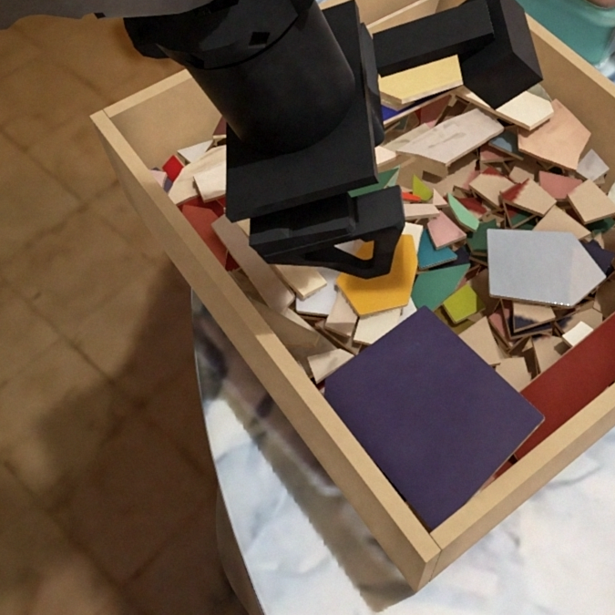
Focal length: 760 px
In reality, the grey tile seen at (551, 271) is three inches wide.
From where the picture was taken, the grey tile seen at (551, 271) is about eighteen inches away.
